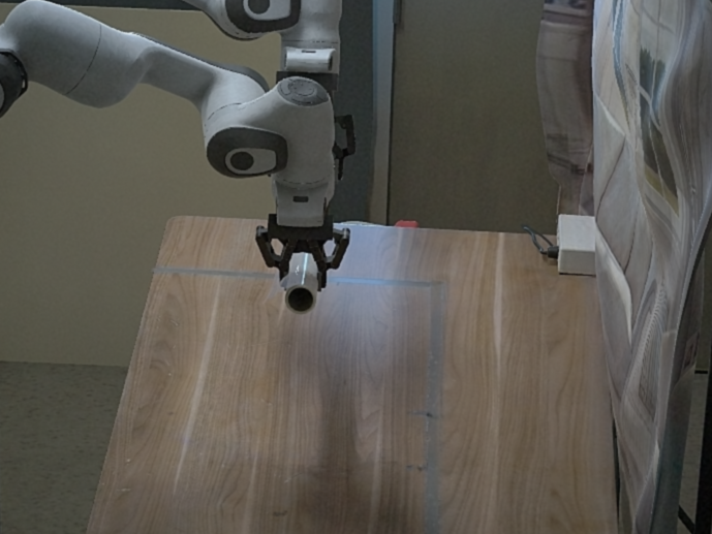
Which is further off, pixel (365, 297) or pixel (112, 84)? Pixel (365, 297).
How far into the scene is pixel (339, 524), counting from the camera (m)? 4.23m.
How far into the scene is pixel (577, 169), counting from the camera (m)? 5.17m.
